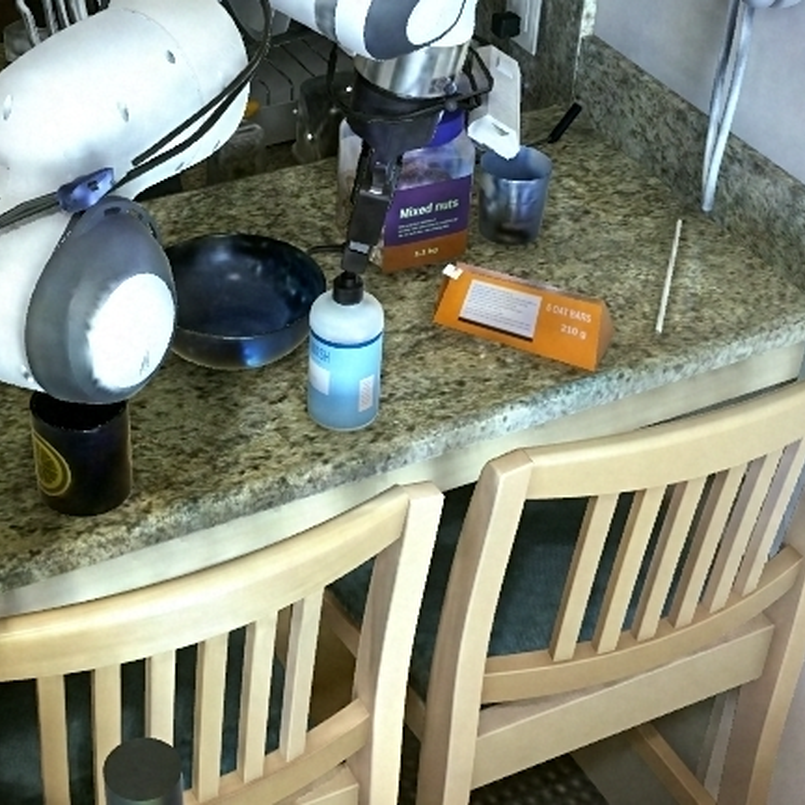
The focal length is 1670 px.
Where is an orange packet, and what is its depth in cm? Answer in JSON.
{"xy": [502, 300], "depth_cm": 166.5}
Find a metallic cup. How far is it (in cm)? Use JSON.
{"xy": [507, 218], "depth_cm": 177.9}
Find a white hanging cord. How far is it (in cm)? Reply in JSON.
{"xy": [709, 163], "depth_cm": 181.2}
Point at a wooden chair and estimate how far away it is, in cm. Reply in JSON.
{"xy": [610, 621], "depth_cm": 162.6}
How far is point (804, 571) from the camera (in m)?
1.78
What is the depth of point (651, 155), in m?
1.92
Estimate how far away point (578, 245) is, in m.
1.81
